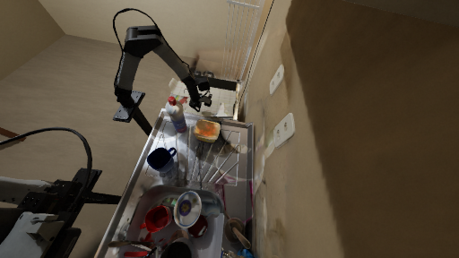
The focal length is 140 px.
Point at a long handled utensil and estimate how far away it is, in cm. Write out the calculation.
Location: (235, 227)
Opposite edges: (225, 238), (244, 231)
Span in the image = √((244 − 225)² + (238 − 231)²) = 20 px
Real span ≈ 7.2 cm
Distance from the camera = focal length × real span / span in the image = 140 × 7.2 / 20 = 50.4 cm
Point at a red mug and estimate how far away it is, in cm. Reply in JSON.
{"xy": [152, 216], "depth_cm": 63.7}
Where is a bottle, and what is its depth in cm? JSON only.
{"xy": [181, 124], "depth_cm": 65.4}
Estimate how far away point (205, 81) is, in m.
0.748
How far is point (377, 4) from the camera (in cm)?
11.7
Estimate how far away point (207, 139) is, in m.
0.670
